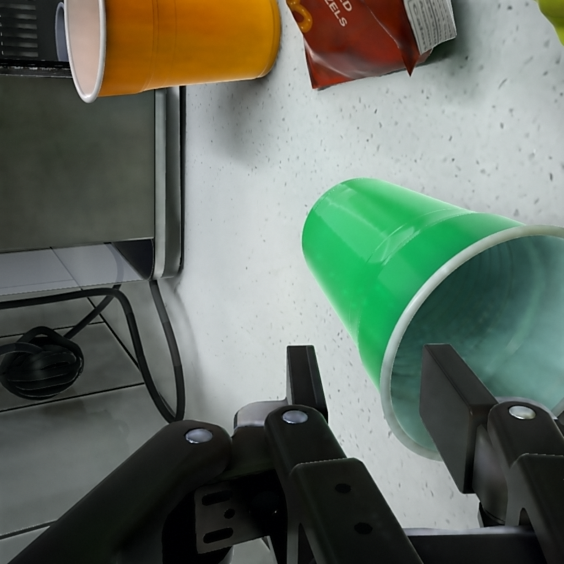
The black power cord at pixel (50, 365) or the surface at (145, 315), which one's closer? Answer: black power cord at pixel (50, 365)
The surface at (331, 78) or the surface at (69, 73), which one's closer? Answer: surface at (331, 78)
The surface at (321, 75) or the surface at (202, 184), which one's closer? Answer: surface at (321, 75)
